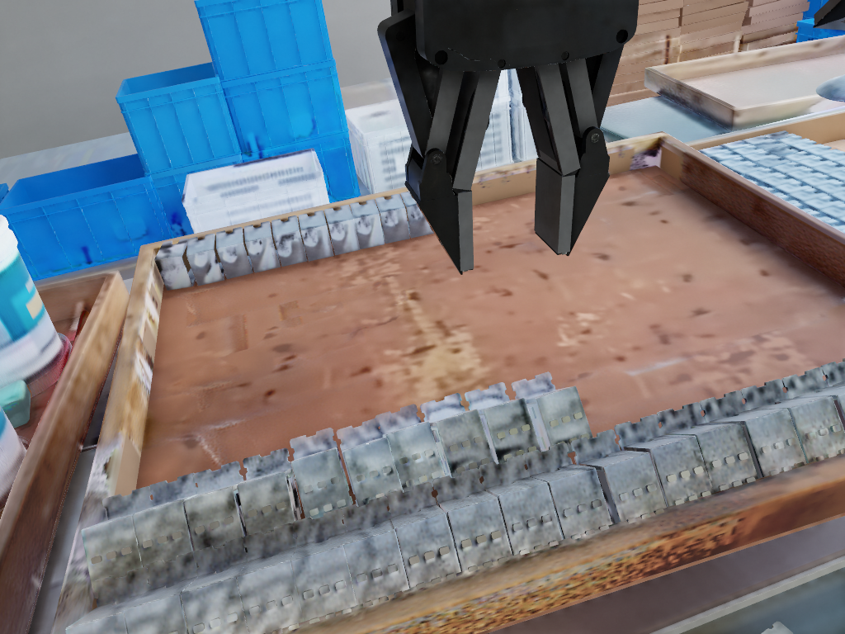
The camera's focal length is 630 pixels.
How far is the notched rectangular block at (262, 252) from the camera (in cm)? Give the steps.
True size ~ 3.7 cm
Edge pixels: (256, 228), (267, 269)
Size in the image = sqrt((267 - 256)**2 + (269 - 228)**2) = 42 px
Depth = focal length * true size / size in the image = 630 * 3.7 / 42 = 55.5 cm
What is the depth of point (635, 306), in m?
0.44
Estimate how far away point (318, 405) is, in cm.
39.9
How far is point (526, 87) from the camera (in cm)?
26.2
